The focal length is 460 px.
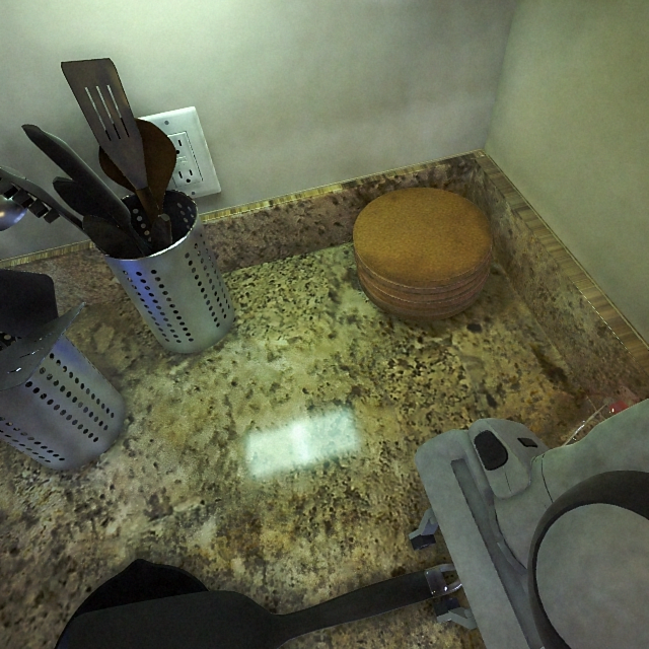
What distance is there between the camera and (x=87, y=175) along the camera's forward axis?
43.4cm

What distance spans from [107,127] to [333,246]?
35.5 cm

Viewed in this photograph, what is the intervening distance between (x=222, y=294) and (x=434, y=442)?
325 mm

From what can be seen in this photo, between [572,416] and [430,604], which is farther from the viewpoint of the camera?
[572,416]

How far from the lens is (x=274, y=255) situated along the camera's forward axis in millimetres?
701

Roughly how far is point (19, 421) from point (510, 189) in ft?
2.047

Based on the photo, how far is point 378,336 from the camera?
612 mm

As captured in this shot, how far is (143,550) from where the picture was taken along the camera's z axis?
0.477 meters

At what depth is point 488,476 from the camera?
0.364m

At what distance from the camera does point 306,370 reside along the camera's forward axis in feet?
1.933

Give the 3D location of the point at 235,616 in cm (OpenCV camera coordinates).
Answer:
(-7.8, 25.6, 40.6)

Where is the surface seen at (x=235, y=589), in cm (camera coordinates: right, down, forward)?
(-8.6, 25.7, 44.9)

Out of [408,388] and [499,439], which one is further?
[408,388]

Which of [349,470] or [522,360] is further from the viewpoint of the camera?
[522,360]

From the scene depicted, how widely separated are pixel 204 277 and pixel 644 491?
1.514ft

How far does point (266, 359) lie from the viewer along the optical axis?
0.604m

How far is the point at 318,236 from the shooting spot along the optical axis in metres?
0.696

